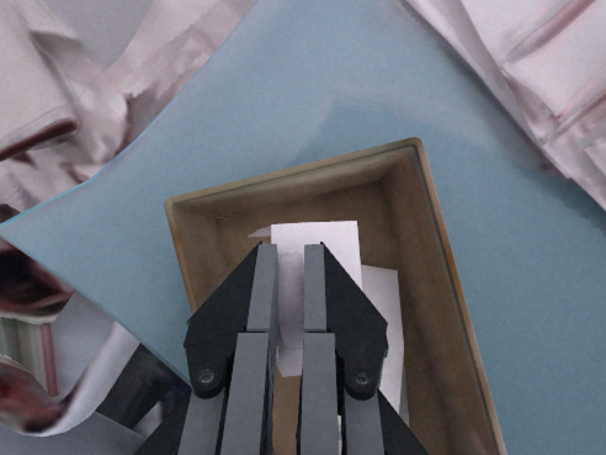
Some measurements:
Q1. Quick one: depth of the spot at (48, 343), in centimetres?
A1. 61.5 centimetres

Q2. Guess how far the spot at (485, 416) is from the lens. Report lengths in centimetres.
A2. 22.7 centimetres

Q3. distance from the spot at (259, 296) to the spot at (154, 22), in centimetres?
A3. 77.8 centimetres

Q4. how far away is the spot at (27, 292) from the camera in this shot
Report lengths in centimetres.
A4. 61.4 centimetres

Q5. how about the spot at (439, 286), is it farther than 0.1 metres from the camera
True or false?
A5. True

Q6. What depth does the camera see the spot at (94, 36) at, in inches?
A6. 30.2 inches

